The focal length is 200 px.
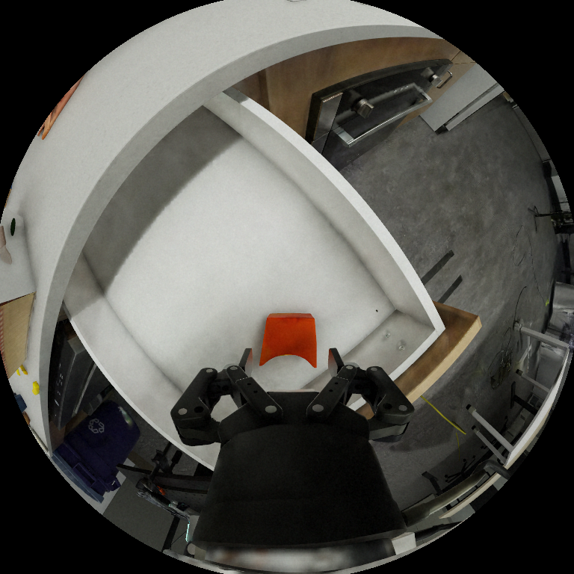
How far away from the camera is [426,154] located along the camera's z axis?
0.881m

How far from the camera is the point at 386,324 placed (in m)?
0.265

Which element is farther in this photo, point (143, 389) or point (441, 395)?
point (441, 395)

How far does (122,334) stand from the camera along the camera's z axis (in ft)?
0.853

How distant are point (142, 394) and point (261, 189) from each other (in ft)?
1.137

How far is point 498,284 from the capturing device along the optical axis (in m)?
0.999

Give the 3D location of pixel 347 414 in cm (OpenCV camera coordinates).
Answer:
(3.3, 7.1, 9.4)

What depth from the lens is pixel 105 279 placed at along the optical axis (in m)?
0.265

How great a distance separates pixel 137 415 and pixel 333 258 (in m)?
1.915

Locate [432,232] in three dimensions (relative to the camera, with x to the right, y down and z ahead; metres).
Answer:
(0.858, -0.320, 0.951)

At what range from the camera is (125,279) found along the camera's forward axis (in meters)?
0.266

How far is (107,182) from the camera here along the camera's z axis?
106 mm

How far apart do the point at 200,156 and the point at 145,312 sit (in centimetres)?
26.0

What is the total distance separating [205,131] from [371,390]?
39.2 centimetres

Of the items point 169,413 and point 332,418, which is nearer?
point 332,418

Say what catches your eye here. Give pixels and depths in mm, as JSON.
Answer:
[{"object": "oven door", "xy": [342, 151], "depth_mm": 515}]

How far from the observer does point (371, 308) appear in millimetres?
274

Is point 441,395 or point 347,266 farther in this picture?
point 441,395
